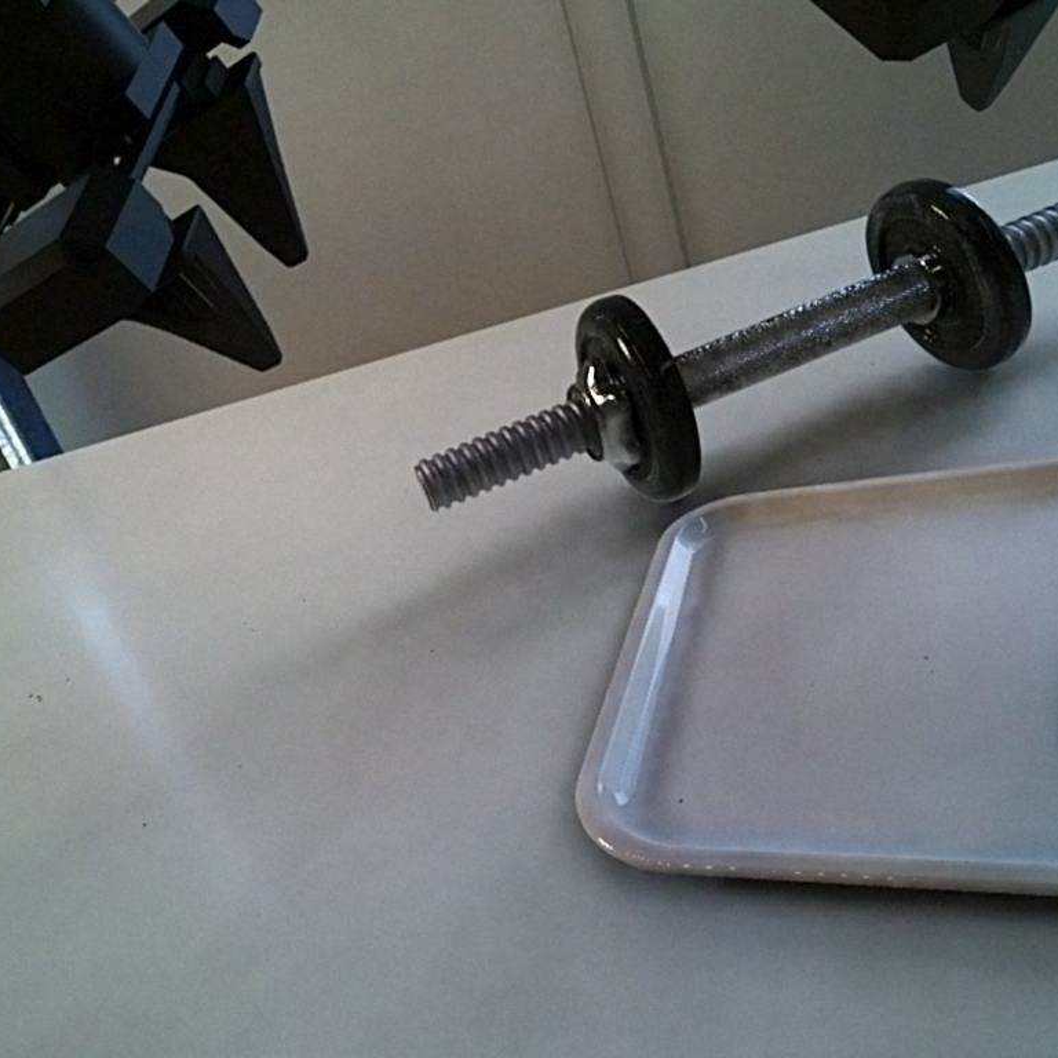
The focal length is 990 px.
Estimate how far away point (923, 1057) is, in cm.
20.2
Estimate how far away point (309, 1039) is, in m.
0.255
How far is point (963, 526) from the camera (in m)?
0.351
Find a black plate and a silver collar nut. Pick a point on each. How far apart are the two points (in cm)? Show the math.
Black plate: pixel (656, 415), depth ≈ 39.6 cm
Silver collar nut: pixel (613, 448), depth ≈ 42.6 cm
Gap in the image plane ≈ 1.6 cm
Depth gap = 42.6 - 39.6 = 3.0 cm
Total distance = √(gap in the image plane² + depth gap²) = √(1.6² + 3.0²) = 3.4 cm
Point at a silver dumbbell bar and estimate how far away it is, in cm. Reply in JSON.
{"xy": [726, 372], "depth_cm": 43.0}
